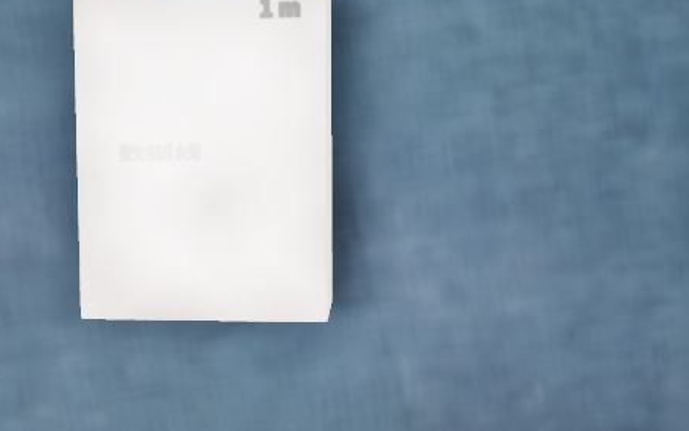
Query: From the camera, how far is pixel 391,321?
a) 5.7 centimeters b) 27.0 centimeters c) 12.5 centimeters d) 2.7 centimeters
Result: b
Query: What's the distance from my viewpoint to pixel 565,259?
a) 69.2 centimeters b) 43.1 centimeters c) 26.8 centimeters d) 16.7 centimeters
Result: c
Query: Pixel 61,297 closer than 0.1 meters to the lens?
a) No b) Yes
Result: a
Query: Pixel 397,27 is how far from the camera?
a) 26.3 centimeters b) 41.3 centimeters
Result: a
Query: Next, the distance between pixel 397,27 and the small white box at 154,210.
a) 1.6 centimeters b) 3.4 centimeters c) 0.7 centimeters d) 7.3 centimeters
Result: d
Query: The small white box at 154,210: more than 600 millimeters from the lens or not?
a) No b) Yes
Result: a
